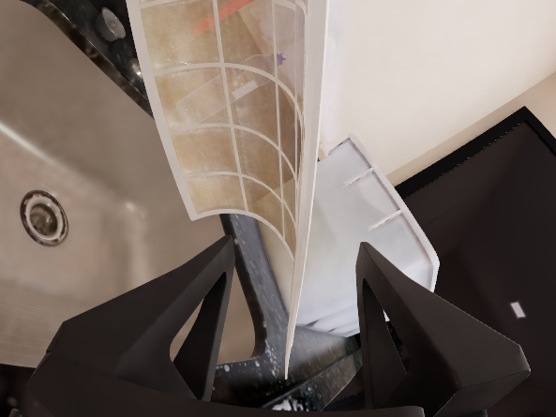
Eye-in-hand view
(1) Where does the point at (308, 406) sit laterally compared with the fingertips? Answer in a sentence.
Solution: The TCP must translate sideways to align with the point at (308, 406), by 14 mm right.
(2) The point at (299, 371), left or right of the fingertips, and how much? Answer in a sentence.
Solution: For the fingers to line up with the point at (299, 371), the hand should shift 1 mm right.
(3) How far must I translate sideways so my jaws align with the point at (272, 312)? Answer in a sentence.
Solution: Measured sideways from the fingers, the position of the point at (272, 312) is 46 mm left.
